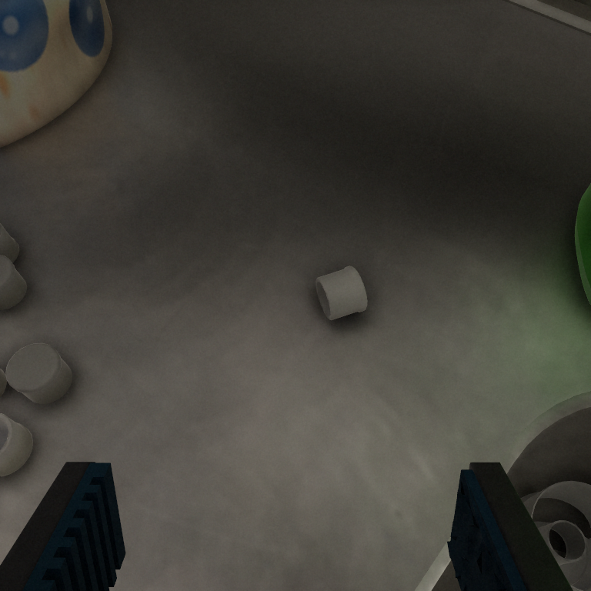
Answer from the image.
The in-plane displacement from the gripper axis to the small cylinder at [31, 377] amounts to 10.0 cm to the left and 2.7 cm down.
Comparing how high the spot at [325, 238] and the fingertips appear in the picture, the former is higher.
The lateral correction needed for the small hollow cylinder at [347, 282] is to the right.
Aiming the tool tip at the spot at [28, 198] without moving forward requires 13.7 cm to the left and 2.2 cm up.
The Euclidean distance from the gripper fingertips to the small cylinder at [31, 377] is 14.1 cm.
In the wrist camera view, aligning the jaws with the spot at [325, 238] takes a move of 1.7 cm to the right and 0.8 cm up.
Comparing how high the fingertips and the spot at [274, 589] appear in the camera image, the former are higher.
